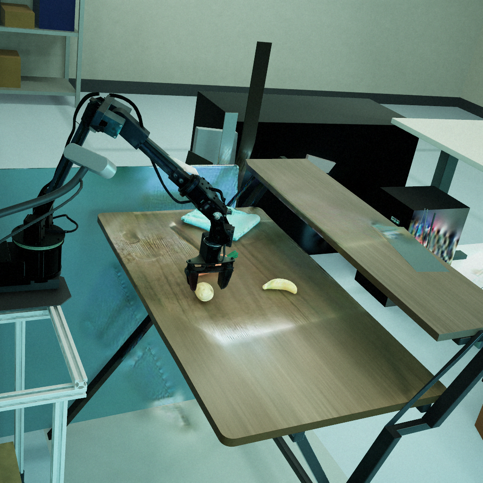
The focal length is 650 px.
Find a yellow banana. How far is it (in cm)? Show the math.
Position in the image: (288, 286)
Edges: (266, 283), (296, 287)
Span in pixels = sqrt((296 - 266)^2 + (287 - 283)^2) = 30 px
Real span: about 6.5 cm
Distance = focal length * real span / span in pixels = 650 * 6.5 / 30 = 140.8 cm
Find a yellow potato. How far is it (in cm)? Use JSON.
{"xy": [204, 290], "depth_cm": 130.5}
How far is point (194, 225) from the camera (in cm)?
162.2
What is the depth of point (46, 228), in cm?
127.0
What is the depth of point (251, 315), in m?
1.30
